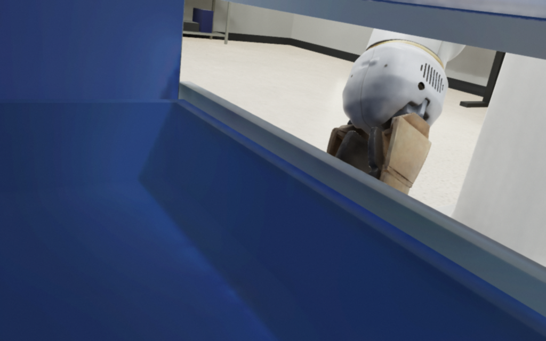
**Less than 0.2 m between the lens and the spot at (415, 59)? (Y/N)**
N.

**depth from camera for the spot at (85, 156)**
~0.530 m.

**Please report the distance between the lens and the spot at (320, 321).**
~0.365 m.

